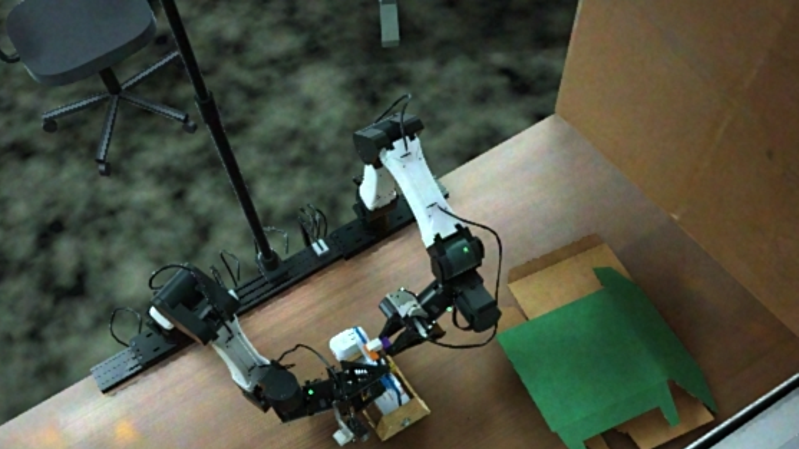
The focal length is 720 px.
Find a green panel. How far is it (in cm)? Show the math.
Pixel: (601, 327)
Edge pixels: (540, 256), (654, 447)
Size in the image = sqrt((654 - 540)^2 + (447 - 256)^2) = 222 px
Real size ≈ 44.8 cm
Depth = focal length * real size / size in the image = 720 * 44.8 / 222 = 145.3 cm
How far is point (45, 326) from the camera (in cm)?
249.5
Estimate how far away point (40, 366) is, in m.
2.420
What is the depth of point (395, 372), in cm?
143.3
